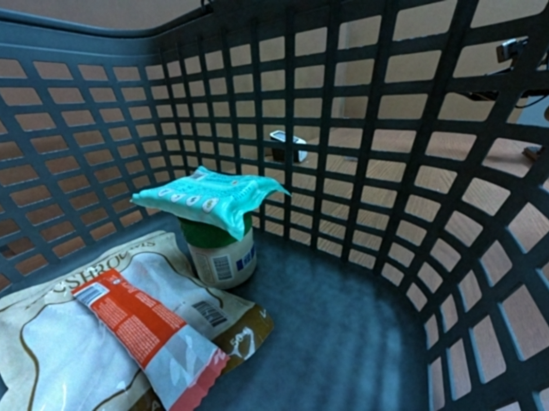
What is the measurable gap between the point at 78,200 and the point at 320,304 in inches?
17.60

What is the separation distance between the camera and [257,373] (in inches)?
5.39

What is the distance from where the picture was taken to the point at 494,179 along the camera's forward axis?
10.6 centimetres

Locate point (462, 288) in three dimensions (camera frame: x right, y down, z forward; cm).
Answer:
(20.9, 9.3, 21.6)

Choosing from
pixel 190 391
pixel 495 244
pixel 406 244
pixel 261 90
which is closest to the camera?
pixel 190 391

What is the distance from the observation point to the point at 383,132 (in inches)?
41.33

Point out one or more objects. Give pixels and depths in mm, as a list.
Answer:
- grey plastic basket (339, 351): 147 mm
- red packet (182, 378): 103 mm

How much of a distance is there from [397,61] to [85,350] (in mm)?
1462

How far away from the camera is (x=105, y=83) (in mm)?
237

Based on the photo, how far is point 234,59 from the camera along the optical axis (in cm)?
54.9

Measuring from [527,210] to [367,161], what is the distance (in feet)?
1.360

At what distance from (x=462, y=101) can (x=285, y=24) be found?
4.159 ft

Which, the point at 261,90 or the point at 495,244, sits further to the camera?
the point at 495,244

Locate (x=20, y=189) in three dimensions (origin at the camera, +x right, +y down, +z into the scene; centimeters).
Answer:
(-25.5, -1.6, 19.5)

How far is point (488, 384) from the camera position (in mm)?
77

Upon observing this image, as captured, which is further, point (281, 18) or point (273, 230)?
point (273, 230)

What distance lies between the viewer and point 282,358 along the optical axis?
14.4 centimetres

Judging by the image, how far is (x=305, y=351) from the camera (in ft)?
0.484
